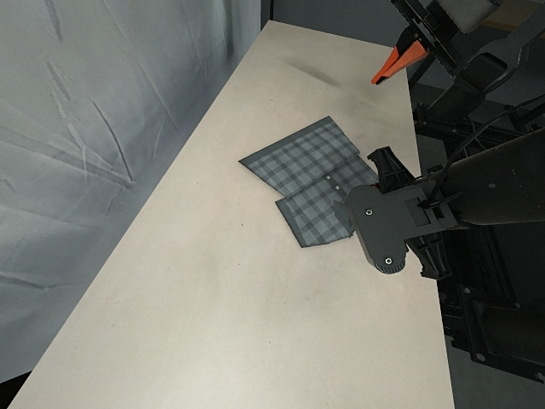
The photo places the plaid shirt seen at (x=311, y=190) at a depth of 41.1 centimetres.
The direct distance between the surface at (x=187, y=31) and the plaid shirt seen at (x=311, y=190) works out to 62.5 centimetres.
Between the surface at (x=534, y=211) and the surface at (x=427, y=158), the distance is 199.0 centimetres.
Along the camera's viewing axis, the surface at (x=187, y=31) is 50.6 centimetres out.
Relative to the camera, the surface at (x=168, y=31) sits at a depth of 44.6 centimetres.
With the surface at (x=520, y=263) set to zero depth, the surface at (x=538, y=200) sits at -29.3 centimetres.
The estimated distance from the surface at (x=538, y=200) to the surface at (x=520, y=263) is 54.4 centimetres.
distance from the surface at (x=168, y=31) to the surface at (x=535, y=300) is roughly 109.7 centimetres
